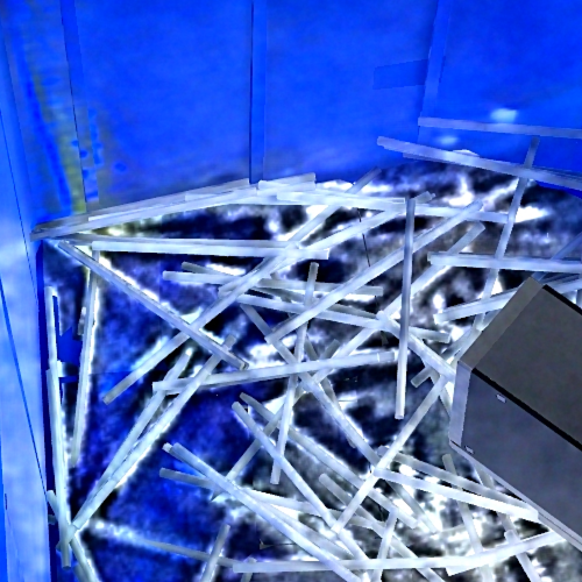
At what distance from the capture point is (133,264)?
3.425 feet

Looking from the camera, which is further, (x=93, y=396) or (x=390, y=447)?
(x=93, y=396)

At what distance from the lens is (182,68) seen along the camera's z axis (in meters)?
0.957

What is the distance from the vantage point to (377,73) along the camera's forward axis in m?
0.984

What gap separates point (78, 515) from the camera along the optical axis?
3.179 feet

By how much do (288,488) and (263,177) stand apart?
0.160 metres

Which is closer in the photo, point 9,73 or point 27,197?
point 9,73

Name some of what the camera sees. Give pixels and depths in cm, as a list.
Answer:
- thin pale stick (410, 226): 97.2 cm

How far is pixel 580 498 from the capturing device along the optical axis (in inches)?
29.14

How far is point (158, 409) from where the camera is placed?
101.1 centimetres

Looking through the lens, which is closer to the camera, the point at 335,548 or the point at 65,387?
the point at 335,548

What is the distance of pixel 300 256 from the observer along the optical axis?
1.007 meters

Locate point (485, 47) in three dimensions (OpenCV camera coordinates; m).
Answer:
(0.090, -0.113, 0.978)

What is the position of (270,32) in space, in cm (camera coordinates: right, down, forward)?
(-0.9, -11.5, 94.3)

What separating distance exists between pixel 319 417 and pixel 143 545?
0.334 ft

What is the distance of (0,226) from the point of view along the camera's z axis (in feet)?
2.781

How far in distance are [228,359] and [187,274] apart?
62 millimetres

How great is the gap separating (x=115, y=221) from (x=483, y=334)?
1.094 feet
